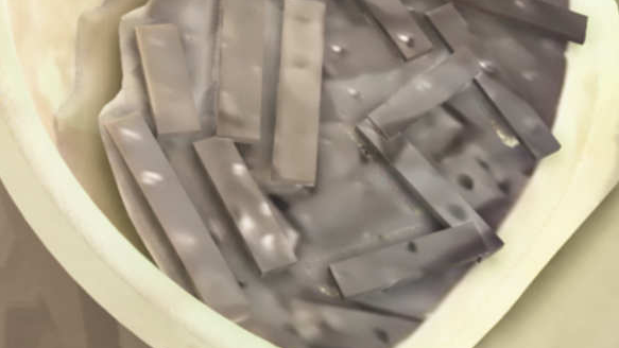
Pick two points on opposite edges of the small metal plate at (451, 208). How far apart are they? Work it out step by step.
Actual size ~ 8.1 cm
Edges: (365, 118), (493, 254)
Size in the image = sqrt((493 - 365)**2 + (254 - 118)**2) = 187 px
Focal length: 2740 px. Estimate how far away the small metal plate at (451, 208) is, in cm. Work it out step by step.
Distance from the camera = focal length * actual size / size in the image = 2740 * 8.1 / 187 = 118.7 cm
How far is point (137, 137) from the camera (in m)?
1.144
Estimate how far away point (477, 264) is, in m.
1.152
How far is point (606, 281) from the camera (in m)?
1.177
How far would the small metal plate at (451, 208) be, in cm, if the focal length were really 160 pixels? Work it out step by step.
Distance from the camera = focal length * actual size / size in the image = 160 * 8.1 / 187 = 6.9 cm
